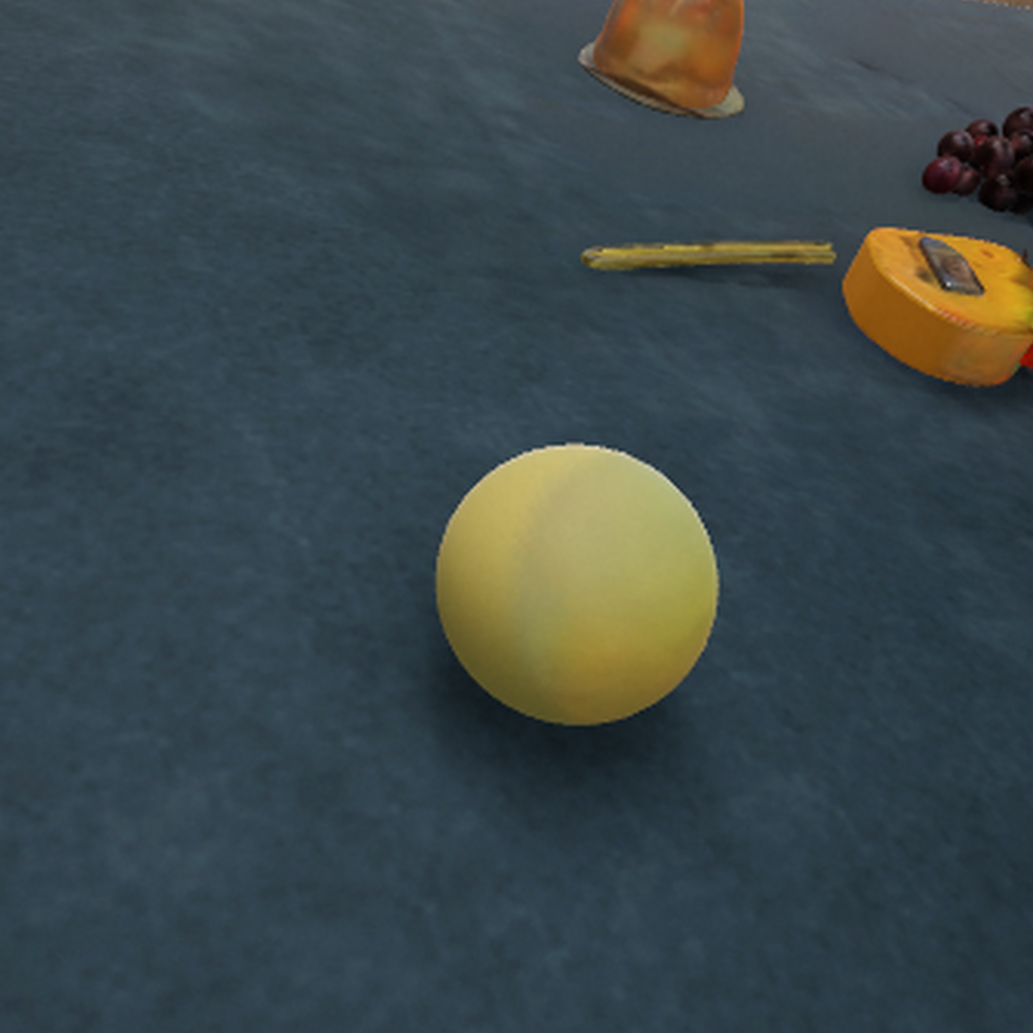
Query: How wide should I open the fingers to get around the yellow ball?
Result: 2.3 inches
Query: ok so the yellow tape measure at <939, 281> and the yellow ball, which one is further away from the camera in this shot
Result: the yellow tape measure
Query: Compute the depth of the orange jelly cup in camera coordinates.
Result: 20.4 inches
